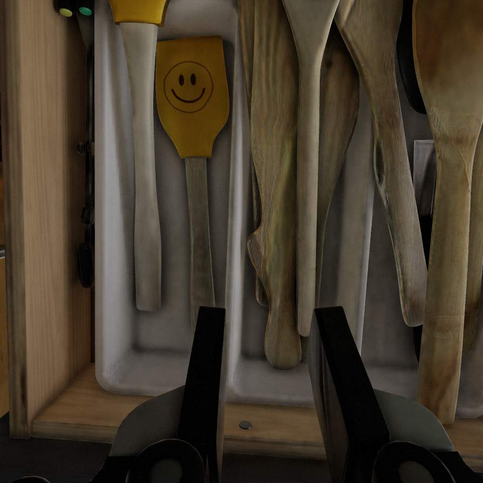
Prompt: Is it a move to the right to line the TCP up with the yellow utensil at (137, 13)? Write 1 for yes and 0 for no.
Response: 0

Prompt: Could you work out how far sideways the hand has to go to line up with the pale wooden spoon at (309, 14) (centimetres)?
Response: Around 3.3 centimetres to the right.

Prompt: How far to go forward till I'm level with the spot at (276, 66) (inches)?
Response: 7.3 inches from the fingertips.

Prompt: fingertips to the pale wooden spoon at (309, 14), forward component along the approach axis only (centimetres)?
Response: Roughly 17.7 centimetres.

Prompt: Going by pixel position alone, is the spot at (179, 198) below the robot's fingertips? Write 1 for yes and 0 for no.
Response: 0.

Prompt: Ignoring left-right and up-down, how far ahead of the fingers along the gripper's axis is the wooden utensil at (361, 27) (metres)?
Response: 0.184 metres ahead.

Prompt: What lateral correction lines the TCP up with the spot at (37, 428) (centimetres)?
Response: Roughly 14.0 centimetres to the left.

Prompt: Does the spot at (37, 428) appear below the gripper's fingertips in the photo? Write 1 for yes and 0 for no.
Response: 1.

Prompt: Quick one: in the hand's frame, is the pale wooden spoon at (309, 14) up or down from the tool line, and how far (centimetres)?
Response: The gripper should go 8.2 centimetres up.

